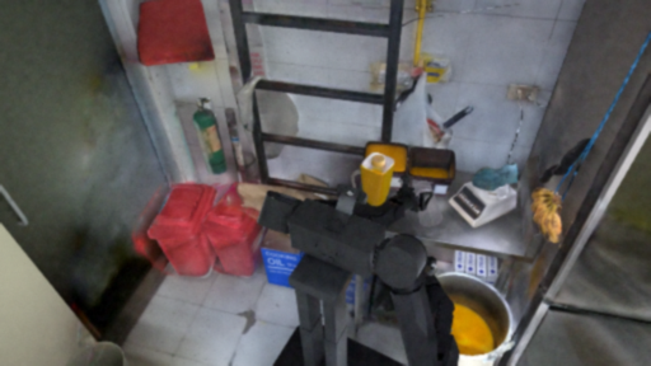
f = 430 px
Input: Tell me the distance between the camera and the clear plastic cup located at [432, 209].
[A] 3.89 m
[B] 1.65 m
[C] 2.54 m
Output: B
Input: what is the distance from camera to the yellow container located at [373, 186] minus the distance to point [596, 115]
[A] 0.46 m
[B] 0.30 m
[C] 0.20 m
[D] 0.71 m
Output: A
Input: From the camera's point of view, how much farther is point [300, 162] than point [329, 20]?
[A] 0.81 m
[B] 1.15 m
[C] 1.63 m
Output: A
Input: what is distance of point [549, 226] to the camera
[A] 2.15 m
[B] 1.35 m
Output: B
